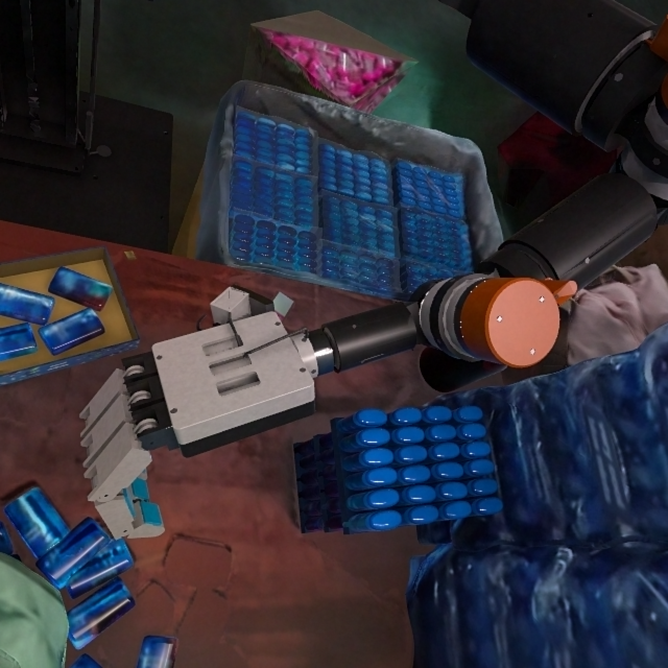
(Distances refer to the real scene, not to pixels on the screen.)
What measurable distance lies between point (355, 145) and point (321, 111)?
0.366ft

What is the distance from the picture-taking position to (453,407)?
656mm

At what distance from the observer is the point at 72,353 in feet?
2.005

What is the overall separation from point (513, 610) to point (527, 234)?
1.225 ft

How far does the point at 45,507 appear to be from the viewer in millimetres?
535

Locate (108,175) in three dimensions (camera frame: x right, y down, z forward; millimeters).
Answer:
(-468, -328, 1093)

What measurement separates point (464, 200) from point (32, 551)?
3.337ft

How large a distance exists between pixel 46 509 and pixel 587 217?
58.8cm

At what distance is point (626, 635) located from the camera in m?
0.434

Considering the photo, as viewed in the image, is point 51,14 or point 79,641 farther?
point 51,14

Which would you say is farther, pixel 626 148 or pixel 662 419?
pixel 626 148

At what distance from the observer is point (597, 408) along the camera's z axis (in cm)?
48.9

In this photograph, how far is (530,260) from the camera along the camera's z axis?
1.473 feet

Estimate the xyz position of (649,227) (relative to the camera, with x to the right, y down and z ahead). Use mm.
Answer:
(286, -97, 478)

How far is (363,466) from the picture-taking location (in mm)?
527

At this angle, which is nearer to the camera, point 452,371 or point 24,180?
point 452,371

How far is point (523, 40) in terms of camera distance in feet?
1.615
